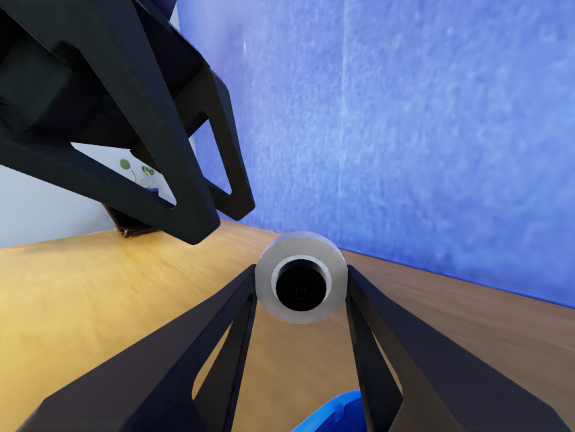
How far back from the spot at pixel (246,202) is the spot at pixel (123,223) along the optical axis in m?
0.489 metres
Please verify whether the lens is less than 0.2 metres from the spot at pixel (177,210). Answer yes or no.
Yes
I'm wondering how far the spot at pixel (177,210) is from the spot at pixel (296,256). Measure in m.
0.054 metres
